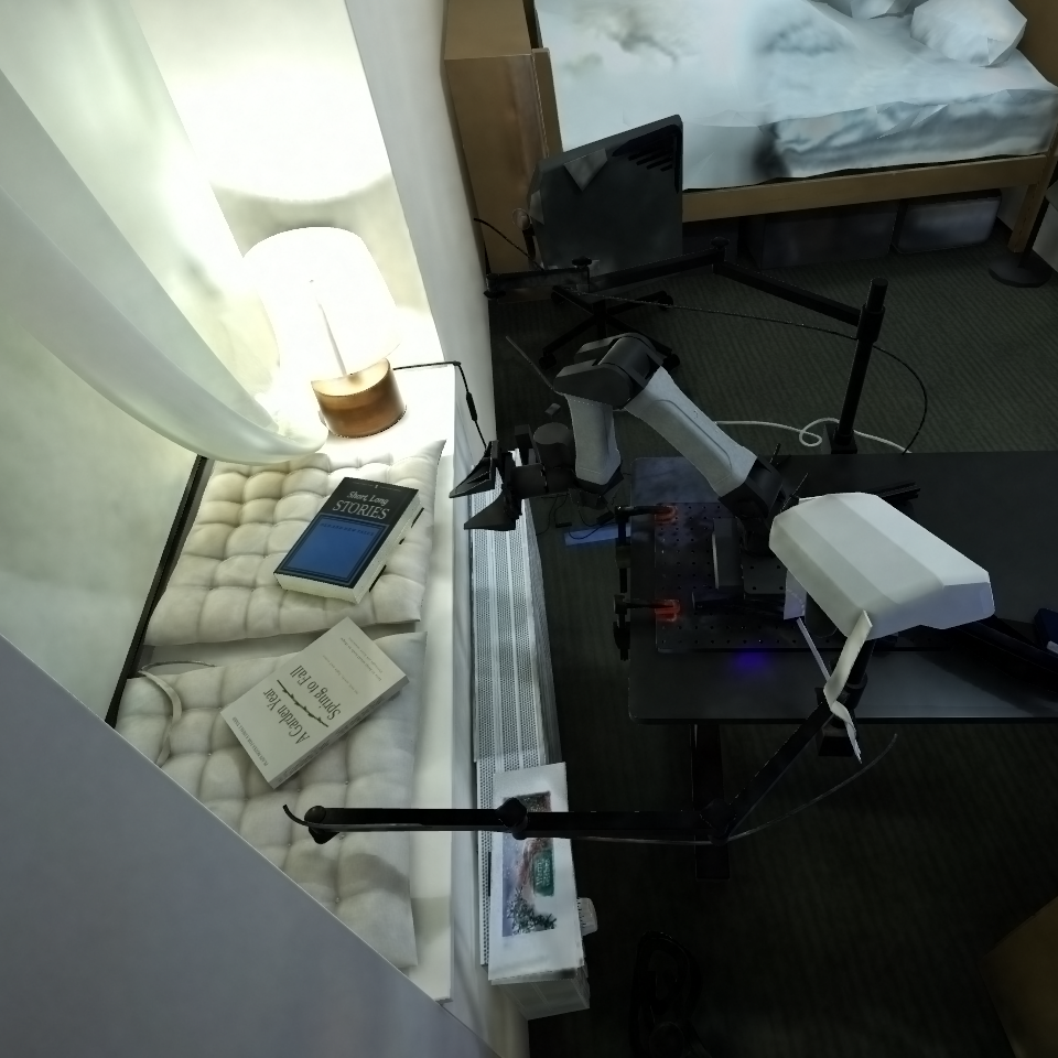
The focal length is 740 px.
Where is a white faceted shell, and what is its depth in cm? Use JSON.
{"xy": [856, 556], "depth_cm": 74.5}
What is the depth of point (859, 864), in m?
1.63
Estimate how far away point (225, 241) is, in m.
1.12
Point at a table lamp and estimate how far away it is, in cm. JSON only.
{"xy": [316, 272], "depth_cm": 130.6}
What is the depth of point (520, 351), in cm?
296.8
